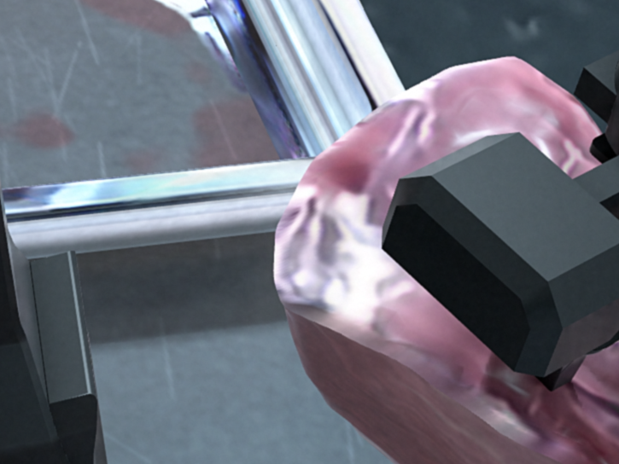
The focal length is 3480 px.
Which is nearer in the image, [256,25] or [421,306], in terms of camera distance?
[421,306]

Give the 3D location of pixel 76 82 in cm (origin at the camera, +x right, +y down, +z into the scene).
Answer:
(-8.5, -5.4, 126.4)

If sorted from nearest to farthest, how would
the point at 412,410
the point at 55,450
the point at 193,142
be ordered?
the point at 55,450 → the point at 412,410 → the point at 193,142

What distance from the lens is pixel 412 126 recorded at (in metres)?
1.02

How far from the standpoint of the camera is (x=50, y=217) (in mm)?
1148

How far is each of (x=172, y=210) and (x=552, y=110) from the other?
0.22m

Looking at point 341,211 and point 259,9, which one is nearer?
point 341,211

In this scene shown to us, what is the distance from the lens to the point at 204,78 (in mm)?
1279

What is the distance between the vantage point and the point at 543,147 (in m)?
1.00

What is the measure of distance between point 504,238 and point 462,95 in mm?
146

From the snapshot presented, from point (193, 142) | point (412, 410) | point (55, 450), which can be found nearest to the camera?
point (55, 450)

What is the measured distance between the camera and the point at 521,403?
3.139 feet

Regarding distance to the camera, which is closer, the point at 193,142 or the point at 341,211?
the point at 341,211

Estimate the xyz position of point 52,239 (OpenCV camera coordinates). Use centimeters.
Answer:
(-8.7, 0.2, 118.2)

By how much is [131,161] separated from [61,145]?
2.5 centimetres

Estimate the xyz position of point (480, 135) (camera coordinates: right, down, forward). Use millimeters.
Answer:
(50, -28, 1009)

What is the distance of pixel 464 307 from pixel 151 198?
11.22 inches

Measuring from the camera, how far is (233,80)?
1281mm

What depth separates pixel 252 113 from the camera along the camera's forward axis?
1.27 m

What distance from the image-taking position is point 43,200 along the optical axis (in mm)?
1150

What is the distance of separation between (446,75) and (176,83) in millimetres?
251

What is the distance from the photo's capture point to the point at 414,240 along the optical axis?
0.90 metres

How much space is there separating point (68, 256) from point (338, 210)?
0.09 m
